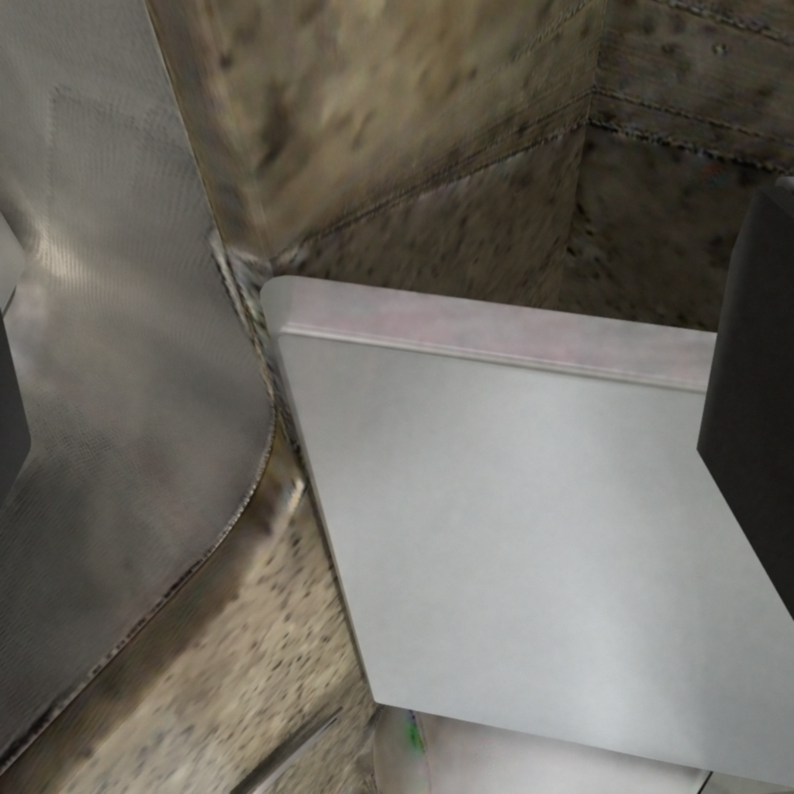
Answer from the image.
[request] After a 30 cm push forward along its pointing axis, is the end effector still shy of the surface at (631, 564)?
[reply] no
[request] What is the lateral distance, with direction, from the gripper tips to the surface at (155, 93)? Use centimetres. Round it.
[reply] left: 4 cm
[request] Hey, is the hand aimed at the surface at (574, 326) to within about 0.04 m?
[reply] no
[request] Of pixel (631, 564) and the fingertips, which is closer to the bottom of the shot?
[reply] pixel (631, 564)
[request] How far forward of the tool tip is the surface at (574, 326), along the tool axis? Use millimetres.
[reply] 112 mm
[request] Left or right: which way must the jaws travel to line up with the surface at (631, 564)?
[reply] right
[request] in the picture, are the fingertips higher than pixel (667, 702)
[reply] yes
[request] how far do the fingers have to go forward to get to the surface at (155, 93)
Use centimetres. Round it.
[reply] 14 cm
